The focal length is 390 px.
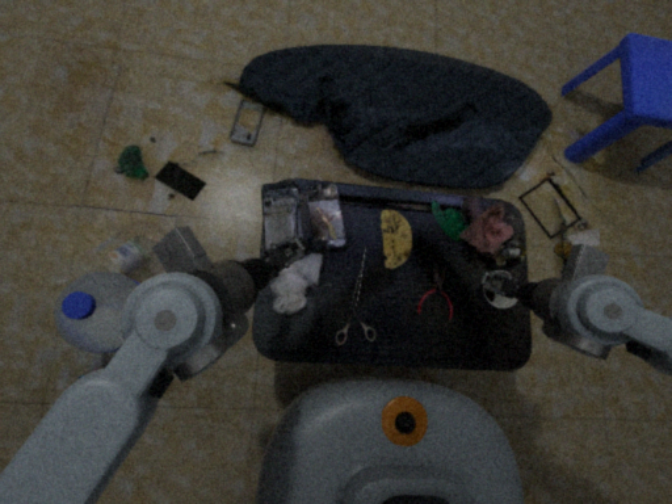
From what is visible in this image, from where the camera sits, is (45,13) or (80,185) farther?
(45,13)

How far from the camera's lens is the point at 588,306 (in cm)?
48.0

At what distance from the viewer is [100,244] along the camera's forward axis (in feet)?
3.421

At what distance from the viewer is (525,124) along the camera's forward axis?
1.260 metres

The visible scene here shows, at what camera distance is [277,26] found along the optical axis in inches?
49.57

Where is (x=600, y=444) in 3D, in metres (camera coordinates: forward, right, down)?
(1.111, 0.752, 0.547)

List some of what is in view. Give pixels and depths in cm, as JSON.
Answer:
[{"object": "black rectangular sheet", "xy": [188, 183], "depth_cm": 110.8}, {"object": "blue plastic stool", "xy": [655, 71], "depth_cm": 109.0}, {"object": "quilted blanket", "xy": [412, 126], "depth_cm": 118.6}, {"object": "opened phone", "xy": [326, 194], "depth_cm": 87.2}, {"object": "pink rag", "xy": [478, 232], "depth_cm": 88.4}]

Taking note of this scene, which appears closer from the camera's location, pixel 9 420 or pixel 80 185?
pixel 9 420

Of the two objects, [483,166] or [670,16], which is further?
[670,16]

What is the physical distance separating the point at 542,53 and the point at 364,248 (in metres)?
1.095

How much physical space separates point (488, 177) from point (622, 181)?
1.659 ft

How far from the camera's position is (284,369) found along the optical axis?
103.8 cm

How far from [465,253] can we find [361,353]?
0.330 m

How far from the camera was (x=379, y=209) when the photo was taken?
891mm

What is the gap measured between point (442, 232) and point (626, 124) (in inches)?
27.01

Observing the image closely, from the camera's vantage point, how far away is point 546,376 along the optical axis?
113.3 centimetres

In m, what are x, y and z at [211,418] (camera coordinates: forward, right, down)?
(0.990, -0.314, 0.421)

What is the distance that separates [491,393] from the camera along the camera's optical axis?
110.0 cm
